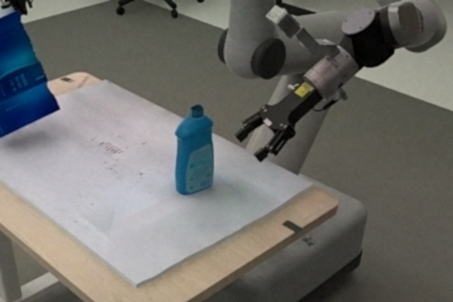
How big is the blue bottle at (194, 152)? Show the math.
Real span ≈ 19.2 cm
Endpoints: (194, 105), (194, 194)
Span in the image = 194 − 105 = 89 px
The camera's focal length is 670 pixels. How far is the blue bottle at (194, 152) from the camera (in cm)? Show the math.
Depth = focal length × real span / span in the image = 670 × 19.2 / 89 = 144.5 cm
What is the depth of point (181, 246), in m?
1.30
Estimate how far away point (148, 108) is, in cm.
179.2
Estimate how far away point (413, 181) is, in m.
2.72
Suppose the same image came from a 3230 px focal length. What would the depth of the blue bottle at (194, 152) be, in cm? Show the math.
Depth = focal length × real span / span in the image = 3230 × 19.2 / 89 = 696.8 cm
